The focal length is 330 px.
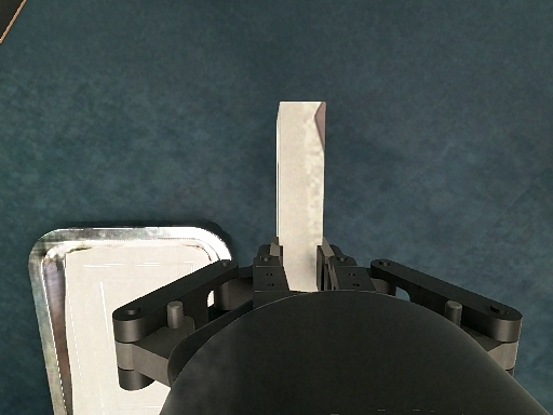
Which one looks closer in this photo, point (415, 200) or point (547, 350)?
point (415, 200)

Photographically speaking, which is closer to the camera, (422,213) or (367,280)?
(367,280)

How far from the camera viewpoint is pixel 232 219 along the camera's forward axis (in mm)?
313

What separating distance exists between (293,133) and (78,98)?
0.745ft

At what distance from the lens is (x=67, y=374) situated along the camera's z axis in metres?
0.330

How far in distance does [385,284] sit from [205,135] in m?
0.214

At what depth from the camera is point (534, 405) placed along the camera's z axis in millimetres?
42

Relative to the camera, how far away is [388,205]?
0.314 meters

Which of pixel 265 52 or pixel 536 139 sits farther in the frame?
pixel 536 139

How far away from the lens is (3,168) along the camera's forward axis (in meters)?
0.298

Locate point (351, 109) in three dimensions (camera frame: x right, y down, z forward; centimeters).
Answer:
(6.7, -8.8, 29.5)

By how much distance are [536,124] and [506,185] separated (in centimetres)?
5.9

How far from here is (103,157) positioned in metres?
0.298

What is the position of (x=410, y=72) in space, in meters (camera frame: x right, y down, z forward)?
(0.119, -0.119, 0.290)

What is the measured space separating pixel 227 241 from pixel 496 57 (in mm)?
293

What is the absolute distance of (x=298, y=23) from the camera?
0.919 ft

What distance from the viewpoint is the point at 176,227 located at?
0.297 m
